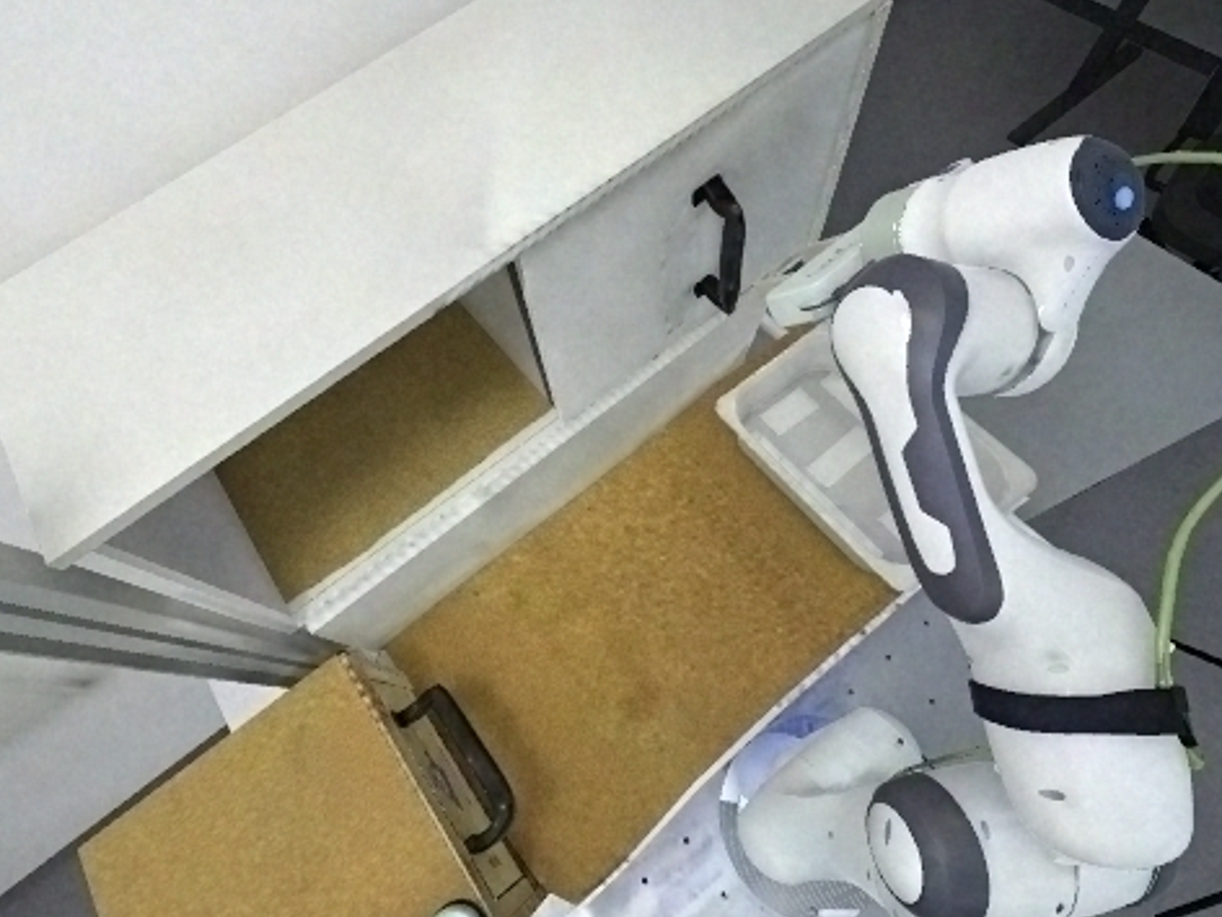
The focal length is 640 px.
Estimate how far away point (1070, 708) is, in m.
0.40
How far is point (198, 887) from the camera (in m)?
0.79
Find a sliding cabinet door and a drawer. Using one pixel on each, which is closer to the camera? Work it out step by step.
Sliding cabinet door: at (601, 286), depth ≈ 76.2 cm
Drawer: at (472, 827), depth ≈ 87.7 cm
Comparison: 76.2 < 87.7
Closer to the camera: sliding cabinet door
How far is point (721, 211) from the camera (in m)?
0.74
